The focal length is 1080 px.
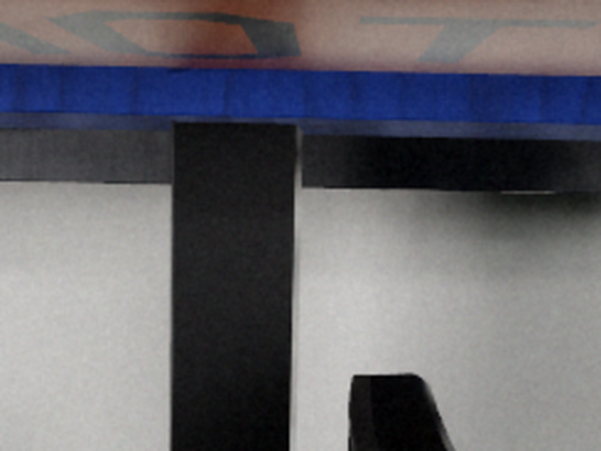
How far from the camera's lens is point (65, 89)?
9.2 centimetres

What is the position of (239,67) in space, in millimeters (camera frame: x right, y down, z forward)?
(-5, -13, 90)

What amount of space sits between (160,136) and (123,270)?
0.074 ft

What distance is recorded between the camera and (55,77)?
92 mm

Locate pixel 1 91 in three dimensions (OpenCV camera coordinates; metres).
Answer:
(-0.025, -0.011, 0.092)

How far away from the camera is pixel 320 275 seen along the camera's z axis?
5.94 inches

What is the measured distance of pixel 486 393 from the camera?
151 mm

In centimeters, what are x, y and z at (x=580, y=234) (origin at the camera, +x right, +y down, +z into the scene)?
(3.9, 0.1, 15.0)

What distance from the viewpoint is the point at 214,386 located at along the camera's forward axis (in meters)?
0.105

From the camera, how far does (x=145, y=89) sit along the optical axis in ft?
0.301

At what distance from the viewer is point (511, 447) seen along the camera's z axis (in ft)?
0.497

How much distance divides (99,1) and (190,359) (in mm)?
56

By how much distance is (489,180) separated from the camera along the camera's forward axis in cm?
13.9

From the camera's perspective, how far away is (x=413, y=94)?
0.091 meters
